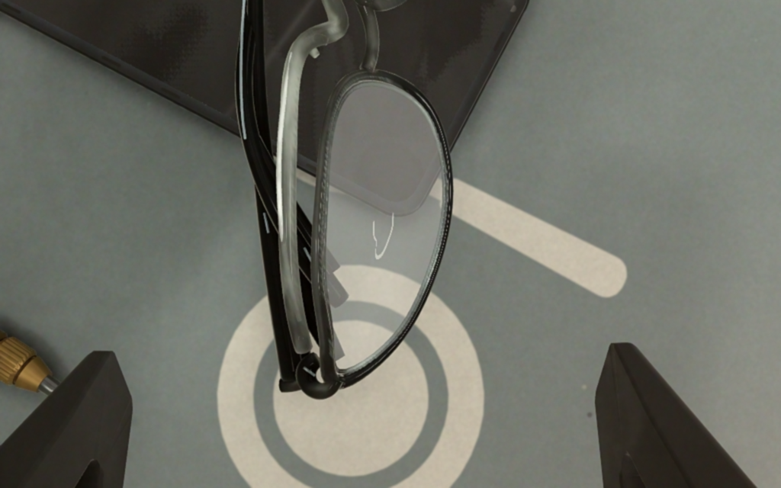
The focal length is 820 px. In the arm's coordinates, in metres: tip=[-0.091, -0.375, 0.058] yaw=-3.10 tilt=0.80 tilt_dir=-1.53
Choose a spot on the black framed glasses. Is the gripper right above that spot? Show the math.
Black framed glasses: pixel (350, 256)
Going straight down, the gripper lands at: (366, 341)
Offset right in the picture ≈ -0.003 m
Offset up in the picture ≈ 0.017 m
Picture right, in the arm's axes = (cos(yaw), sin(yaw)) = (cos(-3.10), sin(-3.10)) = (-0.999, -0.042)
Picture up, in the arm's axes = (-sin(yaw), cos(yaw)) = (0.042, -0.999)
Move = offset right × picture right + offset up × picture up = -0.003 × (-0.999, -0.042) + 0.017 × (0.042, -0.999) = (0.004, -0.017) m
Goal = tip + move = (-0.091, -0.375) + (0.004, -0.017) = (-0.087, -0.392) m
Length of the move = √(0.004² + (-0.017)²) = 0.017 m
Lined up (within 0.02 m)? 0.017 < 0.02, so yes
